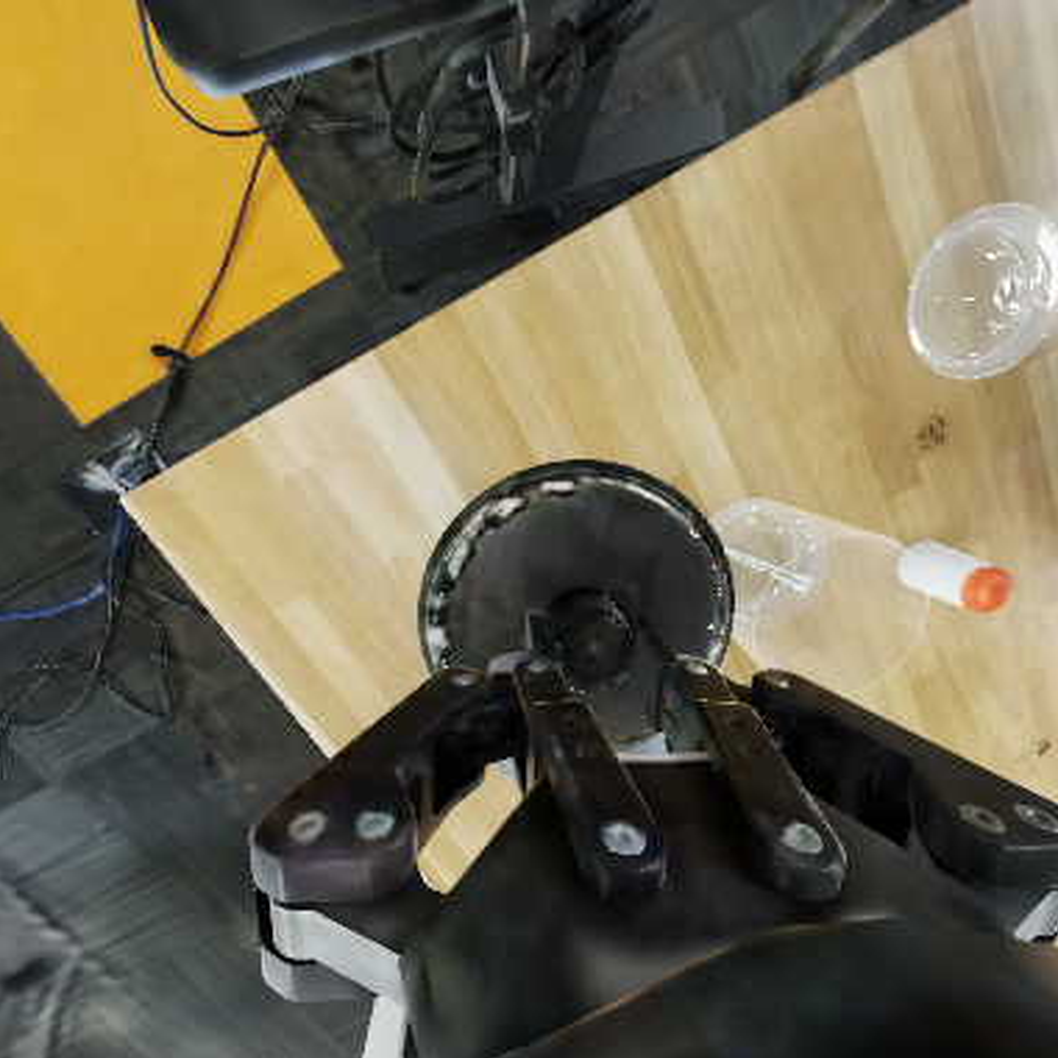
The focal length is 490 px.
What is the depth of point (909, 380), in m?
0.302
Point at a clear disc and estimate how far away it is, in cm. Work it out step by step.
Position in the image: (973, 282)
Edges: (988, 206), (988, 375)
Size in pixels = 375 - 206 = 169 px
True size ≈ 9.2 cm
Depth = focal length · true size / size in pixels = 490 · 9.2 / 169 = 26.7 cm
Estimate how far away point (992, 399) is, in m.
0.309
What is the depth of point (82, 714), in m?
1.128
